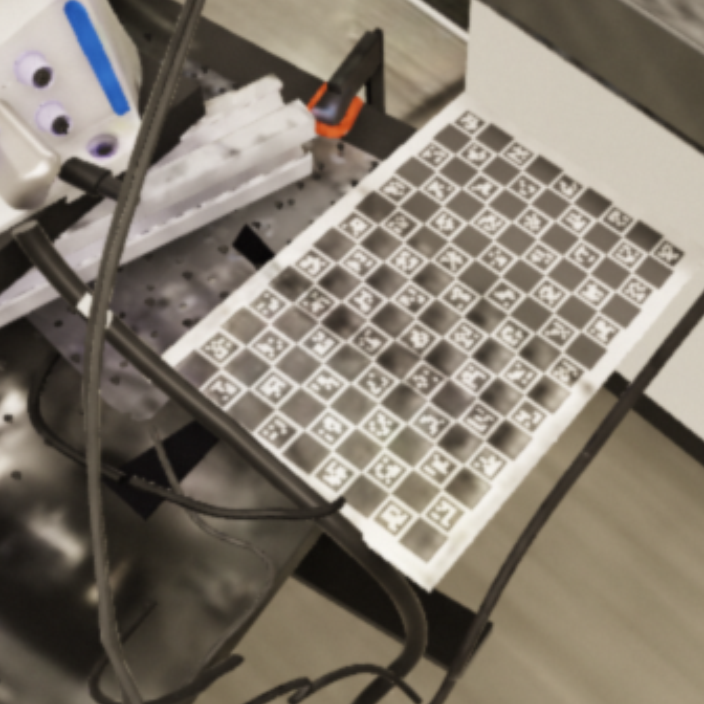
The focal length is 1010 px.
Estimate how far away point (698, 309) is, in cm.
28.0
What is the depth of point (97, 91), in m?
0.531
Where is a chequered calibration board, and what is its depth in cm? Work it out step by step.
Pixel: (472, 290)
Edge pixels: (320, 217), (569, 424)
Size in the image = √((569 - 320)² + (424 - 217)²) = 324 px
Real size ≈ 20.1 cm
Distance = focal length · real size / size in the image = 1010 · 20.1 / 324 = 62.7 cm
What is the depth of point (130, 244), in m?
0.578
